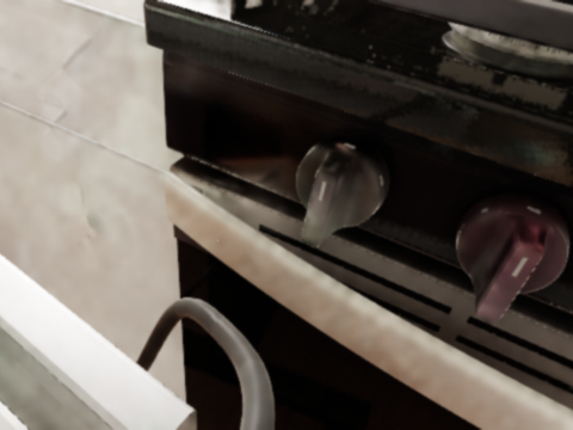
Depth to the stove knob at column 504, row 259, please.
Maybe 19.0 centimetres.

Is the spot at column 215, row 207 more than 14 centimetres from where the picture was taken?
yes

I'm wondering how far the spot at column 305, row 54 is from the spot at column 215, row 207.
Around 12.1 centimetres.

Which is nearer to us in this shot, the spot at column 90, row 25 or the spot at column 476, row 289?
I'd say the spot at column 476, row 289.

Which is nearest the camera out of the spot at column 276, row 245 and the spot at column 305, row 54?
The spot at column 305, row 54 is the nearer one.

